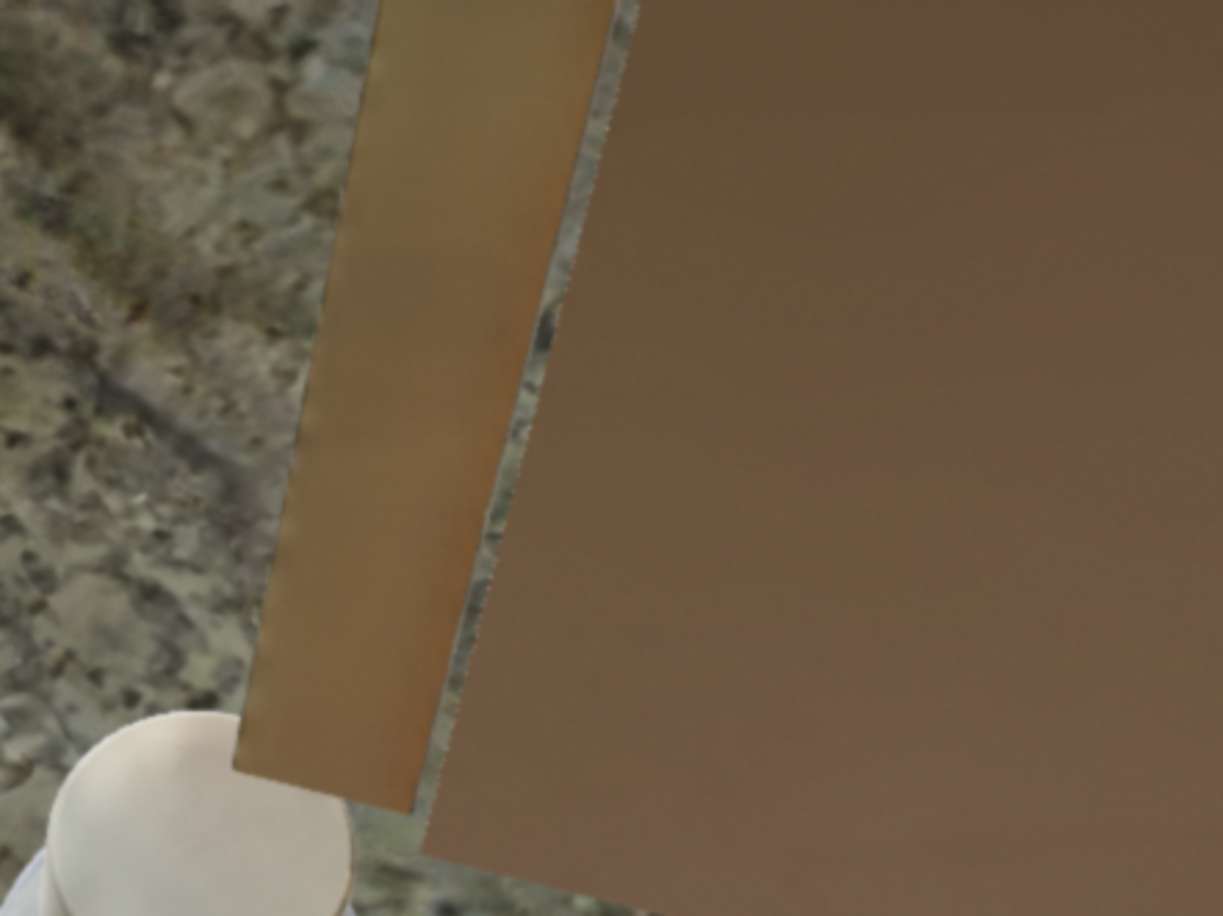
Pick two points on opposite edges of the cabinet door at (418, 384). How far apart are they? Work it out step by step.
Actual span ≈ 1.9 cm
Opposite edges: (310, 356), (516, 409)
Apparent span = √((516 - 310)² + (409 - 356)²) = 213 px
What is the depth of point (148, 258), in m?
1.350
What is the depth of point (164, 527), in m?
1.324
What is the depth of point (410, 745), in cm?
63.9
